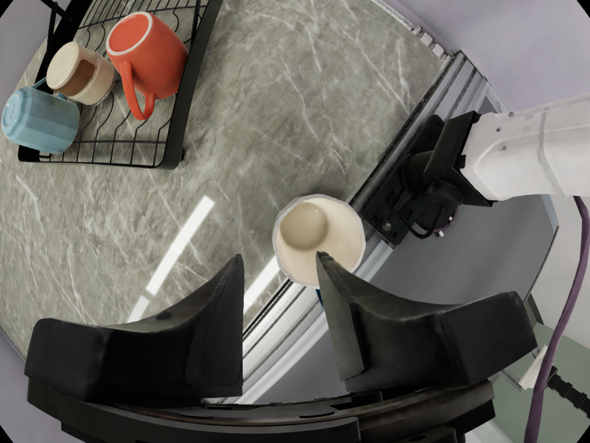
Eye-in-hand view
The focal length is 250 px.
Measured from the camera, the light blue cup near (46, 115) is 17.4cm away.
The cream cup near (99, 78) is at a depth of 21.1cm.
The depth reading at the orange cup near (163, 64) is 19.5cm.
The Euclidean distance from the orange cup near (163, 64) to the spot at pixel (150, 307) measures 32.7cm.
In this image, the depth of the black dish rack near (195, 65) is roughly 24.1cm.
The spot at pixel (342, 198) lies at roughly 32.4cm from the camera.
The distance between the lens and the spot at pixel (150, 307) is 31.5cm.
